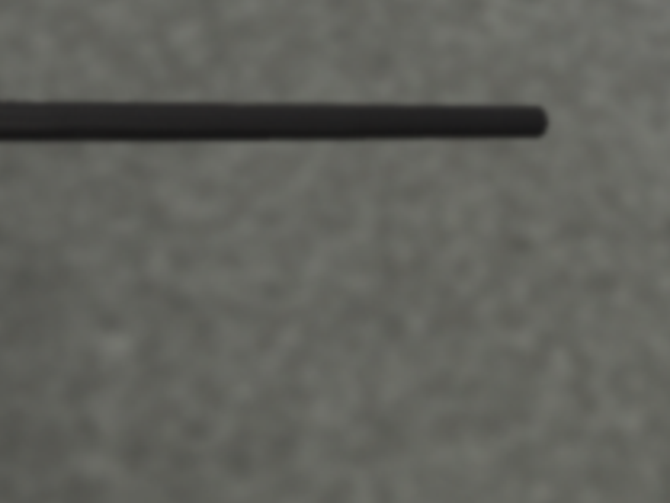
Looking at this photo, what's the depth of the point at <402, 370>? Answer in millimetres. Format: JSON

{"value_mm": 1034}

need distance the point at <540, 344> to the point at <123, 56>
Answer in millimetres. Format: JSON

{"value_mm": 302}

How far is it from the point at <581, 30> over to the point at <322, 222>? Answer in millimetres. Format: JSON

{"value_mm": 215}

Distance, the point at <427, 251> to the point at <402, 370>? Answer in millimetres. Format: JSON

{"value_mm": 75}

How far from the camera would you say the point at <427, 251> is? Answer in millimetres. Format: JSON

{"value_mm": 1059}

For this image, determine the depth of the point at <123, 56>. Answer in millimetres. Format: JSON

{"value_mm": 1063}

